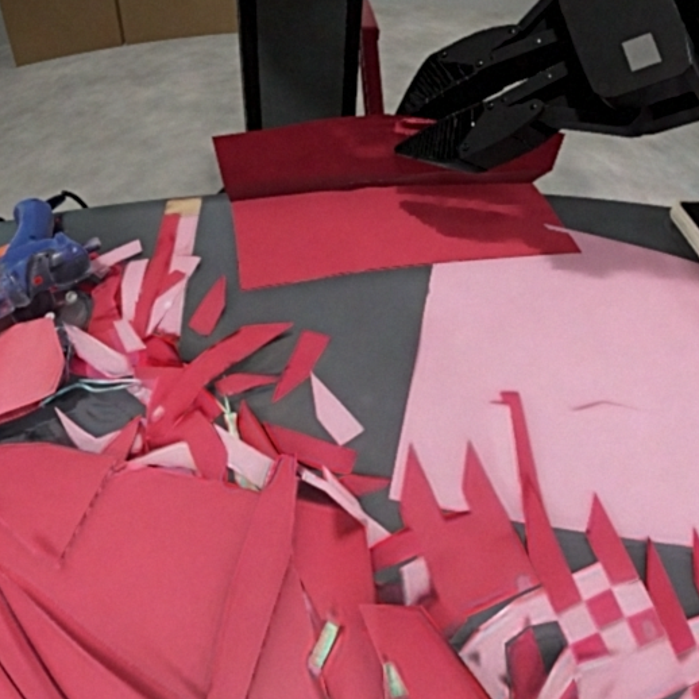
The camera sees the loose red strip at (267,564) at a depth of 20.5 cm.
The camera depth at the red paper sheet at (394,213) is 35.2 cm.
Pixel (475,680) has a depth from the camera of 16.9 cm.
Seen from the camera, pixel (481,124) lies at a depth of 25.9 cm.
The camera is separated from pixel (362,611) by 18.7 cm.
Pixel (414,92) sits 29.0 cm from the camera.
Checking pixel (221,676) against pixel (456,481), the farther from the camera turns out to be pixel (456,481).
Pixel (584,520) lies at roughly 23.1 cm from the camera.
